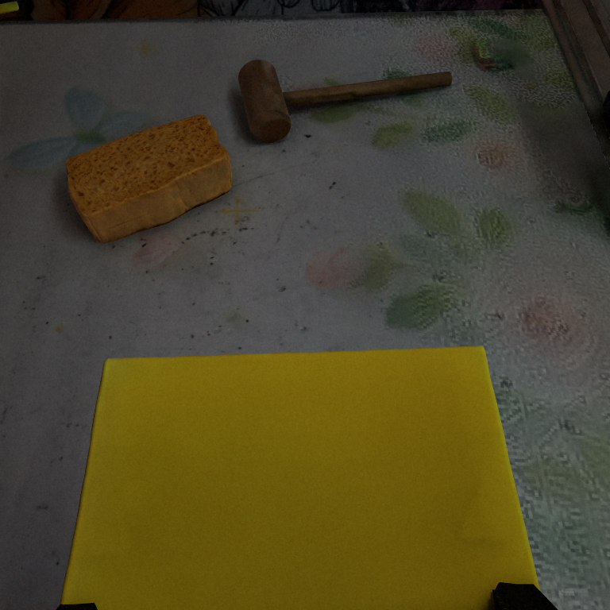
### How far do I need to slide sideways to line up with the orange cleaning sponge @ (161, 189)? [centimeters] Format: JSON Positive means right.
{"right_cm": -9.2}

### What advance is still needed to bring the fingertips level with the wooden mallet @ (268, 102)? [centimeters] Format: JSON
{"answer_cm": 40.9}

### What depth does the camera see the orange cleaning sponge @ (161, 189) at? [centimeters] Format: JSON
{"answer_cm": 40.4}

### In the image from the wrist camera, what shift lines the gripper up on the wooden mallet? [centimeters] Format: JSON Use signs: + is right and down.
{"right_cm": -2.1, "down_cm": -1.6}

